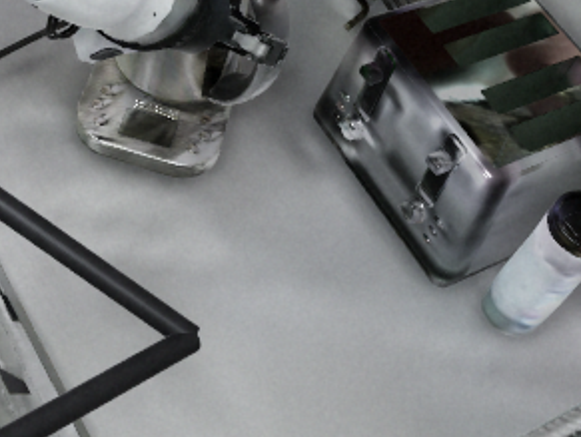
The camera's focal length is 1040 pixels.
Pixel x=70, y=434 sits 113.7 cm from the camera.
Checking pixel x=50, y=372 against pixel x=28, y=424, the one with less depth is pixel x=28, y=424.
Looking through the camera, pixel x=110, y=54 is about 89.9 cm away.
